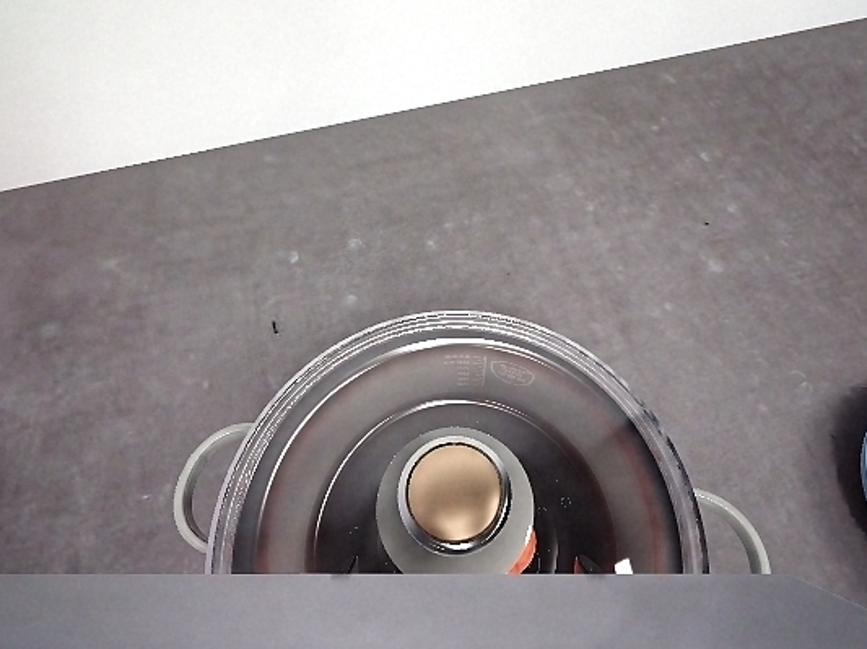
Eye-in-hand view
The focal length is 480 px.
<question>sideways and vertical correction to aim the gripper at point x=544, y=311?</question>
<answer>Right 0.081 m, then up 0.046 m</answer>
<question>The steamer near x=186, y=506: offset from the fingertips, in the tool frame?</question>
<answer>Left 0.147 m, then down 0.032 m, then forward 0.095 m</answer>
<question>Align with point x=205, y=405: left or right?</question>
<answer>Left</answer>
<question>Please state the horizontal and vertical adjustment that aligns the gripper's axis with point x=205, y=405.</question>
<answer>Left 0.218 m, then down 0.028 m</answer>
